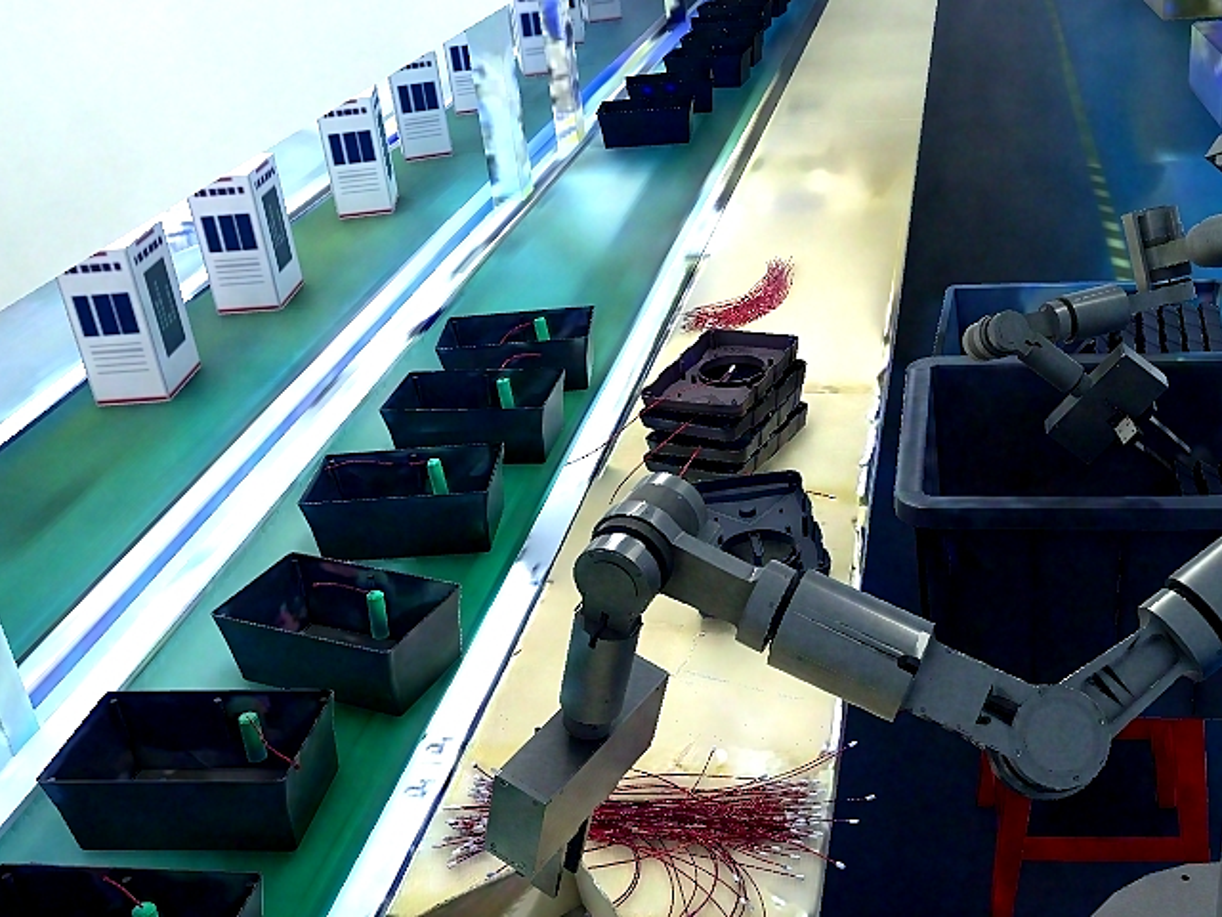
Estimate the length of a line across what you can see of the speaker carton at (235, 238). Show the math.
Real size ≈ 20.2 cm
Edge pixels: (200, 247), (290, 226)
Apparent size = √((290 - 200)² + (247 - 226)²) = 92 px
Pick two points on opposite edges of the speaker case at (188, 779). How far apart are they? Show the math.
Real size ≈ 17.9 cm
Edge pixels: (188, 690), (188, 850)
Apparent size = 850 - 690 = 160 px
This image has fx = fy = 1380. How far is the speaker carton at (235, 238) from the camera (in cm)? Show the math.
Distance = focal length · real size / apparent size = 1380 · 20.2 / 92 = 303.0 cm
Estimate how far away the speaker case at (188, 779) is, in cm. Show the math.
Distance = focal length · real size / apparent size = 1380 · 17.9 / 160 = 154.4 cm
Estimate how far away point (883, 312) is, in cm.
261.1
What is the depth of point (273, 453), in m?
2.346
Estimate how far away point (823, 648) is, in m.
0.899
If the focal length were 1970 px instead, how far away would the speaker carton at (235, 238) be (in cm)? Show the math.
Distance = focal length · real size / apparent size = 1970 · 20.2 / 92 = 432.5 cm
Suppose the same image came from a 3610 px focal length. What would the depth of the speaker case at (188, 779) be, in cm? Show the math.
Distance = focal length · real size / apparent size = 3610 · 17.9 / 160 = 403.9 cm
